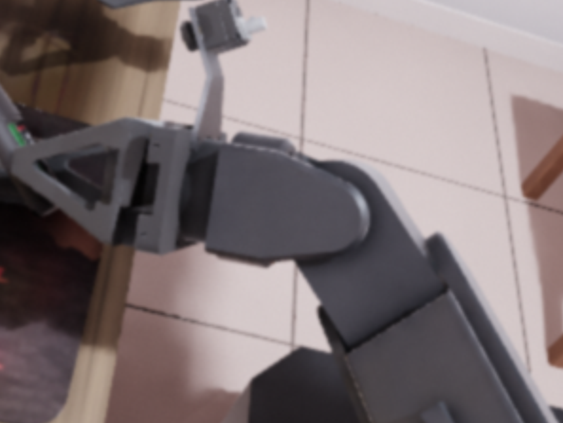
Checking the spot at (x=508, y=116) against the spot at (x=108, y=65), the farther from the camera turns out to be the spot at (x=508, y=116).
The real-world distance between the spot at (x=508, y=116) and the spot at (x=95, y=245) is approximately 159.2 cm.
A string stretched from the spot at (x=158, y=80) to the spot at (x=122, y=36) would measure 5.0 cm.
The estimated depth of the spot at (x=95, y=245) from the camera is 64.2 cm.
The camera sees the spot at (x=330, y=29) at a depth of 206.8 cm.
